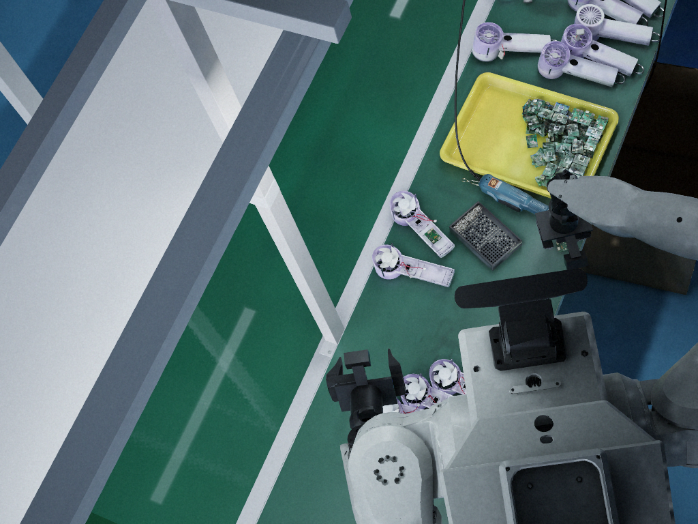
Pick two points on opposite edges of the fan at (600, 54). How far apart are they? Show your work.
Actual size: about 17.6 cm
Edge pixels: (564, 31), (631, 73)
Apparent size = sqrt((631 - 564)^2 + (73 - 31)^2) = 79 px
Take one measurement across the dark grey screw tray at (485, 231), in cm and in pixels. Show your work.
Actual size: about 9.0 cm
Edge pixels: (471, 251), (499, 220)
Apparent size = sqrt((499 - 471)^2 + (251 - 220)^2) = 42 px
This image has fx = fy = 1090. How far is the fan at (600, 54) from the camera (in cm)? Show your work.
Depth = focal length * actual size / apparent size = 1090 * 17.6 / 79 = 242.8 cm
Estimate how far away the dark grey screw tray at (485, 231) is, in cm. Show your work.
Depth = focal length * actual size / apparent size = 1090 * 9.0 / 42 = 233.6 cm
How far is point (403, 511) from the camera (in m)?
1.531
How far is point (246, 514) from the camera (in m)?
2.162
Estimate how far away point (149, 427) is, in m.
2.281
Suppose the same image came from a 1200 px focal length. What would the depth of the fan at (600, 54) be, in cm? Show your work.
Depth = focal length * actual size / apparent size = 1200 * 17.6 / 79 = 267.3 cm
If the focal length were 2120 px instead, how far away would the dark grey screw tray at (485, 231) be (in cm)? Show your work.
Depth = focal length * actual size / apparent size = 2120 * 9.0 / 42 = 454.3 cm
